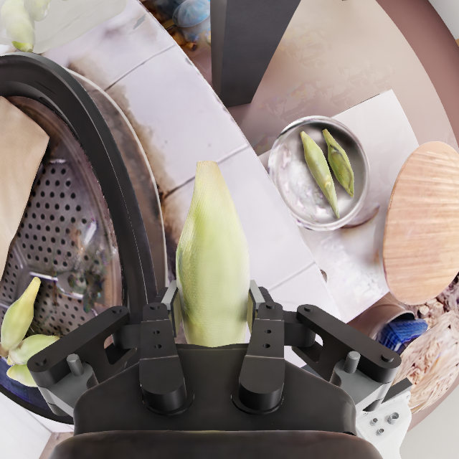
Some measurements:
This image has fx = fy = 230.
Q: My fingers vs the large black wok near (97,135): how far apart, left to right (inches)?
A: 4.2 inches to the left
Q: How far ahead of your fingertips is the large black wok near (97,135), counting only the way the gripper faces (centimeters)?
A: 5.4 centimeters
